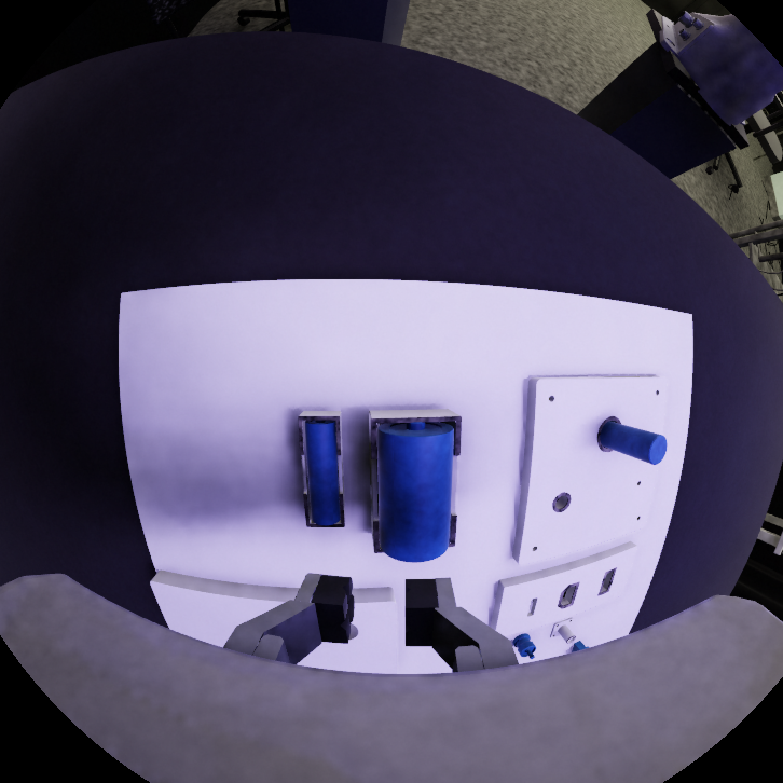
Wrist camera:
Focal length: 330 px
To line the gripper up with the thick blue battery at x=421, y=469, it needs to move 1.5 centimetres to the right.
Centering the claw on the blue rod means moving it 12.4 centimetres to the right and 3.5 centimetres up.
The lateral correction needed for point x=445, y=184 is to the right.
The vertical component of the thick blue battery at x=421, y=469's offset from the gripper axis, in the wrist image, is 3.4 centimetres up.
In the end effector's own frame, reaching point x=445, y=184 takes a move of 3.1 centimetres to the right, 17.5 centimetres up and 7.4 centimetres forward.
